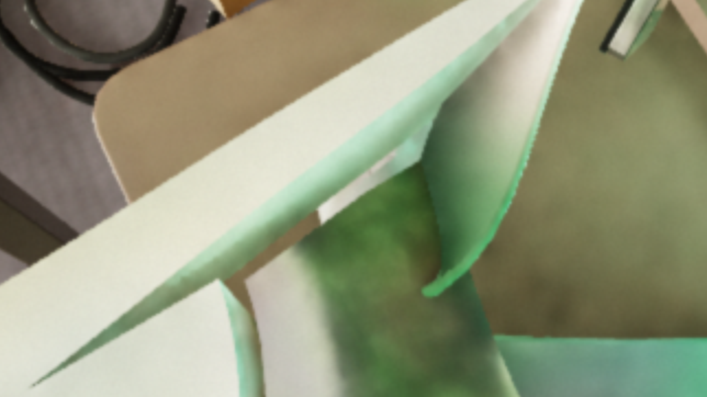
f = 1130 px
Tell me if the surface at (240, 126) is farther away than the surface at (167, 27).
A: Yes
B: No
B

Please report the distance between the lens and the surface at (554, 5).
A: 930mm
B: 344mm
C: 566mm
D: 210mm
D

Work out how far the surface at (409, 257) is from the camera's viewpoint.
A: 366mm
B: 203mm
B

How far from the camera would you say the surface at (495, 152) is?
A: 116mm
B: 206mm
B

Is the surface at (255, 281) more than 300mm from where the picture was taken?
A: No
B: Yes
A

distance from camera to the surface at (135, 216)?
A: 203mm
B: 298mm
A

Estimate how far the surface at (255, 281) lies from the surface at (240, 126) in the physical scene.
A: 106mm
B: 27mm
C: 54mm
A

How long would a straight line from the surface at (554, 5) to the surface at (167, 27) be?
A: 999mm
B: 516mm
A

